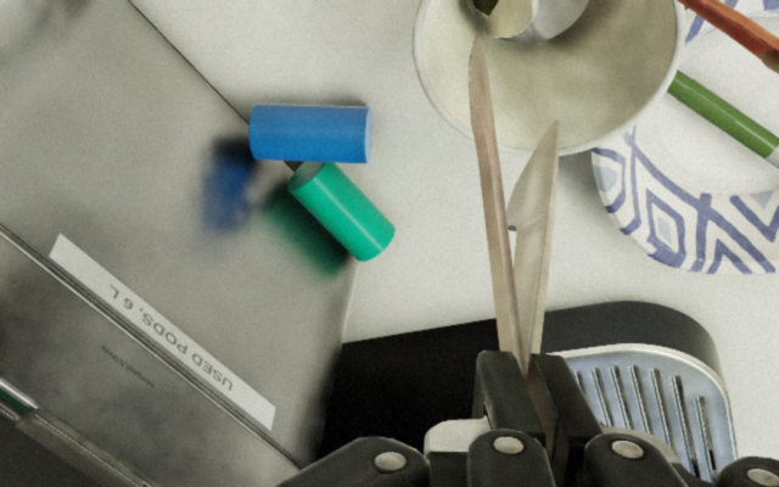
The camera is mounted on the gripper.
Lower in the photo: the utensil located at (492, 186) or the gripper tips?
the gripper tips
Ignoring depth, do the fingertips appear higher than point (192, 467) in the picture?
yes
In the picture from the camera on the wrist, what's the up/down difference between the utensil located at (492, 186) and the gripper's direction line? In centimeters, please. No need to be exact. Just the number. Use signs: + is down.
-4
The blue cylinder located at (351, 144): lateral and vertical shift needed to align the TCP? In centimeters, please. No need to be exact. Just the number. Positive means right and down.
[-4, -2]
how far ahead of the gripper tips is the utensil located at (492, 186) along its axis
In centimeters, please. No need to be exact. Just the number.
4
